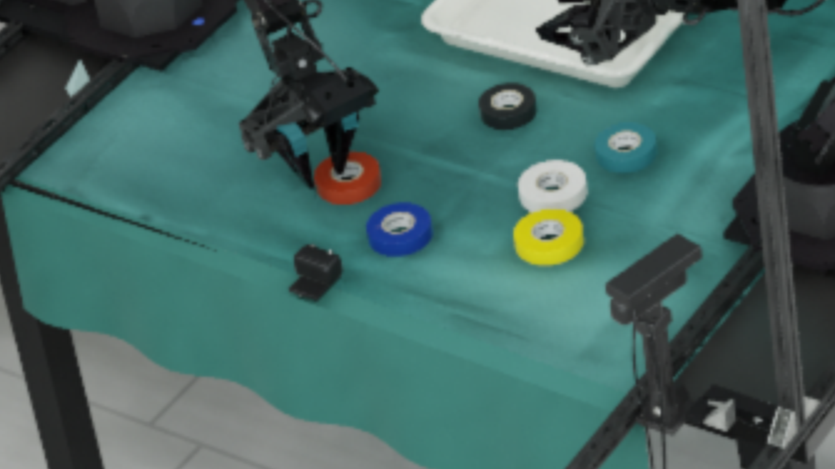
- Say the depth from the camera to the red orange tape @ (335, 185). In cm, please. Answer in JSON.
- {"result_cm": 427}
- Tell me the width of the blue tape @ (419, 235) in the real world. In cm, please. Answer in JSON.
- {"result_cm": 8}
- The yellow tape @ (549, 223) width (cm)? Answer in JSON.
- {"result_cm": 8}
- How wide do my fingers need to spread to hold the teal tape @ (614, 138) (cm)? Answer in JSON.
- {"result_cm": 7}
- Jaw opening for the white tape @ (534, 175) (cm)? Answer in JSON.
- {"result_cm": 8}
